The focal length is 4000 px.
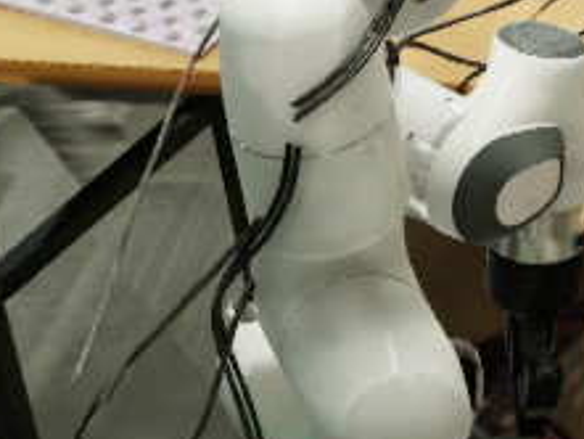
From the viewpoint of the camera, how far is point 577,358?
4213 millimetres

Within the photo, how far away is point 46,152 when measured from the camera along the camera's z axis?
5.073 meters

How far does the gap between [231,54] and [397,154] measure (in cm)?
13.8

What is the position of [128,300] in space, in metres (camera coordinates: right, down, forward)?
(-0.196, 0.096, 4.781)

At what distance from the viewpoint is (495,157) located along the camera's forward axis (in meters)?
2.912

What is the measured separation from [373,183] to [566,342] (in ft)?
5.395

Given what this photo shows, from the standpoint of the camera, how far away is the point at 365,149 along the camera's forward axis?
260.7 cm

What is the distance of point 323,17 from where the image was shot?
256.0 centimetres

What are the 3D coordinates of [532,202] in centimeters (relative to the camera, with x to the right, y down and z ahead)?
(17.7, -1.3, 294.8)

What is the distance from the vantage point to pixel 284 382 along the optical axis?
299.8 cm

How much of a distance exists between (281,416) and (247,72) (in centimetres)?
49.7

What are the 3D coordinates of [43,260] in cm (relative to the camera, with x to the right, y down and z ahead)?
(-25.5, 4.2, 411.2)

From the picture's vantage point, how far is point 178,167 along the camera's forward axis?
499.7 cm

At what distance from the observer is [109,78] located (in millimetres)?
3563

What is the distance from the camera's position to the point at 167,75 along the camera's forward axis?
139.39 inches
